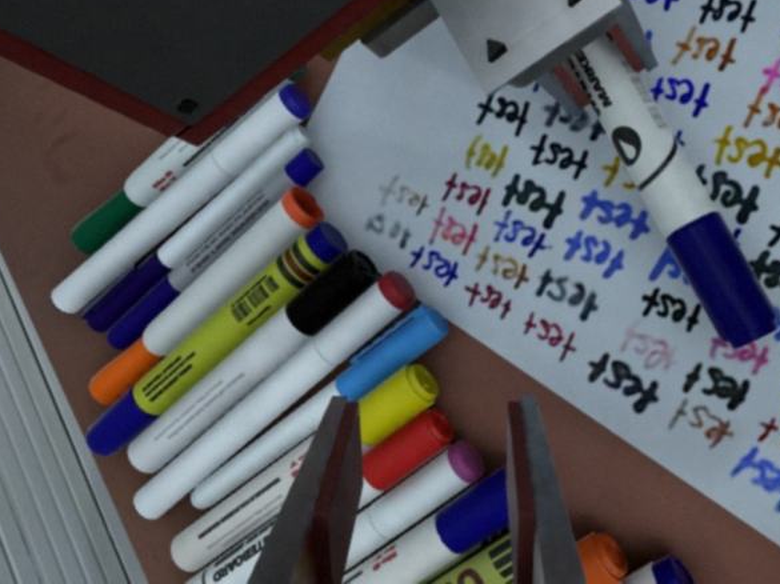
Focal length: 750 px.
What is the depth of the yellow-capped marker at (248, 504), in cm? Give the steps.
Real size ~ 1.6 cm
Edge pixels: (238, 490), (262, 523)
Apparent size = sqrt((262 - 238)**2 + (523 - 490)**2) = 41 px
Depth = focal length * real size / apparent size = 750 * 1.6 / 41 = 29.3 cm
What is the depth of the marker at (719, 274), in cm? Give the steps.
Real size ~ 3.5 cm
Edge pixels: (690, 222), (756, 339)
Apparent size = sqrt((756 - 690)**2 + (339 - 222)**2) = 134 px
Depth = focal length * real size / apparent size = 750 * 3.5 / 134 = 19.6 cm
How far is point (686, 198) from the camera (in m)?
0.200
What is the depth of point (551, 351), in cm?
25.8
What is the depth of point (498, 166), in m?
0.268
